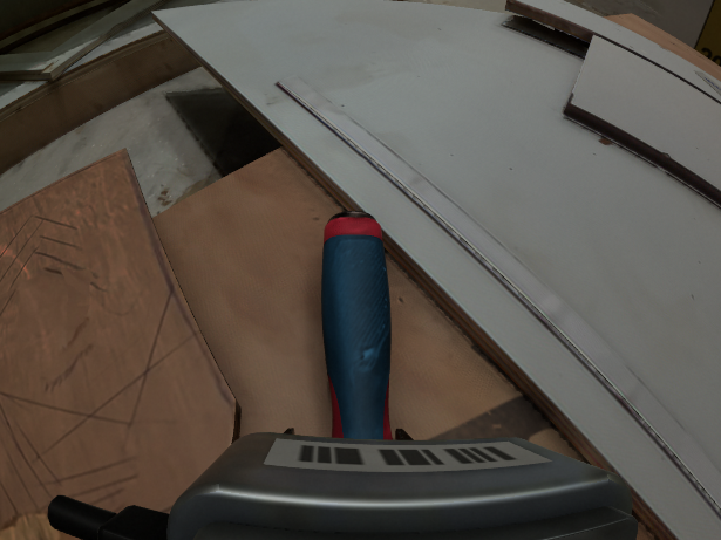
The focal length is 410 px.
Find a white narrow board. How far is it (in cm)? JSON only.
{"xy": [553, 11], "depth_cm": 45.5}
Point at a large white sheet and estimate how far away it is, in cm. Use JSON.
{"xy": [677, 250], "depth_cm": 23.9}
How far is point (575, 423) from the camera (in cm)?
16.5
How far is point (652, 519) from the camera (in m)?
0.130
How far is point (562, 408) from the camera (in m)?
0.171
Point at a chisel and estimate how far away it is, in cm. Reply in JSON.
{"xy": [366, 357], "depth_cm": 17.5}
